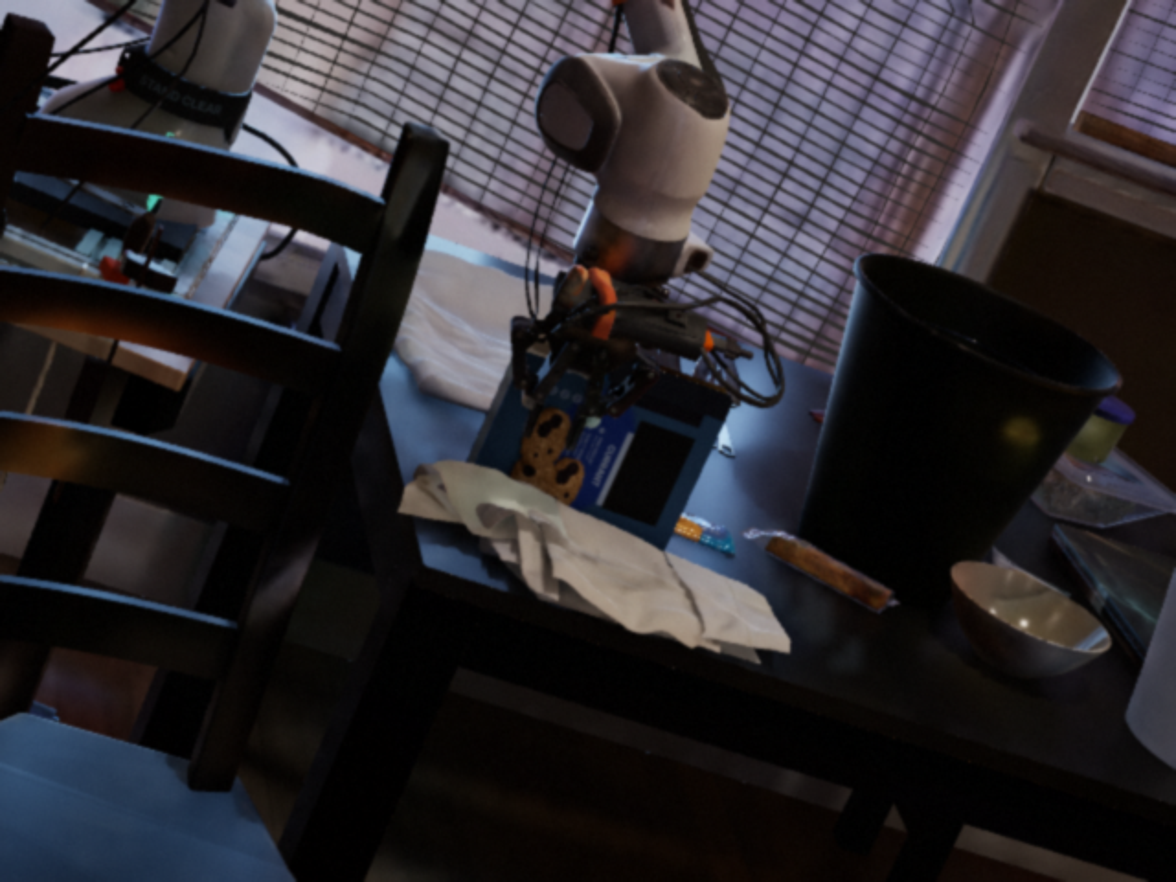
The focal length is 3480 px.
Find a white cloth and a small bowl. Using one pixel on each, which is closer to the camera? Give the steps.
White cloth: at (557, 568), depth ≈ 293.2 cm
Small bowl: at (1015, 603), depth ≈ 335.7 cm
Compare the depths: 293.2 < 335.7
Answer: white cloth
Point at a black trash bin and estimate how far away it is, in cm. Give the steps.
Location: (945, 462)
Edge pixels: (836, 370), (1031, 496)
Apparent size = √((1031 - 836)² + (496 - 370)²) = 232 px
Physical size ≈ 22.1 cm
Depth = focal length · physical size / apparent size = 3480 · 22.1 / 232 = 331.5 cm
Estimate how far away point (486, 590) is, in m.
2.96
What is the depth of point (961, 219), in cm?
452.1
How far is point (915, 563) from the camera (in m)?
3.31
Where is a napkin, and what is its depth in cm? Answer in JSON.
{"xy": [462, 498], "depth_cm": 303.0}
